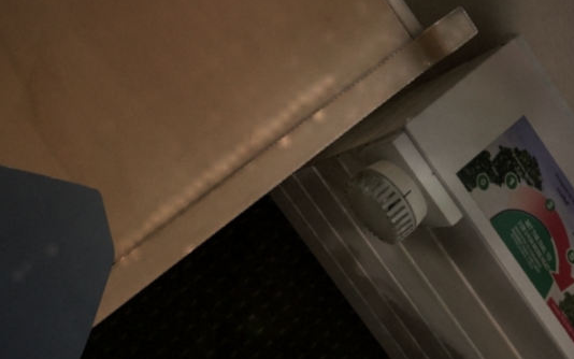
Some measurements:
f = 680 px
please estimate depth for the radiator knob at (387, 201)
18.8 inches
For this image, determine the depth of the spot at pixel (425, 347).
29.8 inches
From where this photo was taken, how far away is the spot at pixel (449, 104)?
19.2 inches
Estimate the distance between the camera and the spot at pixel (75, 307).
3.1 inches
